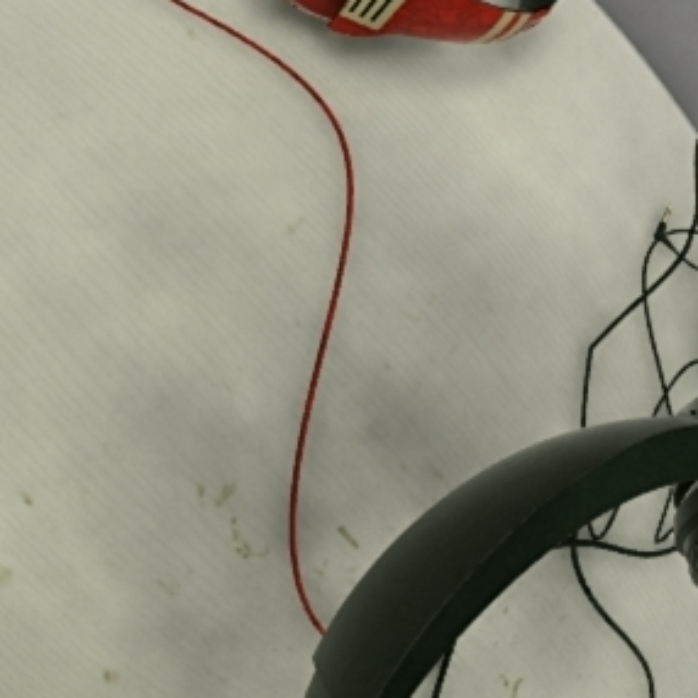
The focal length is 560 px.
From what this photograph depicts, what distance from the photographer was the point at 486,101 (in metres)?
0.259

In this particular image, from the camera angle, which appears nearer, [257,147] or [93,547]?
[93,547]

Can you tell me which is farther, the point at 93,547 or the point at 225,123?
the point at 225,123

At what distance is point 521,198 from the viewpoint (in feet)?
0.845

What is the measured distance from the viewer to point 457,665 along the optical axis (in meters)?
0.222

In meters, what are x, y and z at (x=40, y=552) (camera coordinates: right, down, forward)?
(-0.113, 0.073, 0.171)

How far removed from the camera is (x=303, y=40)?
230 millimetres

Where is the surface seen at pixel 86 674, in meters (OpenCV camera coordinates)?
(-0.099, 0.125, 0.170)

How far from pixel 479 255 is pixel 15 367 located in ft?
0.650

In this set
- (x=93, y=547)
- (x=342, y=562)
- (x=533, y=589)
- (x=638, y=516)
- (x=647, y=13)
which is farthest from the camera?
(x=647, y=13)

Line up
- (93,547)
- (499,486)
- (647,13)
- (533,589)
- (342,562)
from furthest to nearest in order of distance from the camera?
(647,13) > (533,589) > (342,562) > (93,547) > (499,486)

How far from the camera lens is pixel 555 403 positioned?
0.251 meters

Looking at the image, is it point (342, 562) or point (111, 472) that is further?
point (342, 562)

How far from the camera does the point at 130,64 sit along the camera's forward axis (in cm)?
20.3

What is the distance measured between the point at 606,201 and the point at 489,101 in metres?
0.084

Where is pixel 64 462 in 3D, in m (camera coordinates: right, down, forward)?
(-0.102, 0.040, 0.179)

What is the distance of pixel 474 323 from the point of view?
0.240 meters

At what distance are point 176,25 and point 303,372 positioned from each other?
164mm

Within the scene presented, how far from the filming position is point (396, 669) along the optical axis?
59mm

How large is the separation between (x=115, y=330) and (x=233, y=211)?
2.55 inches

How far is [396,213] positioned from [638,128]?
193 mm

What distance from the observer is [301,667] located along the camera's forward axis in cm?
19.9

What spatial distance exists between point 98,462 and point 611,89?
34.6 cm
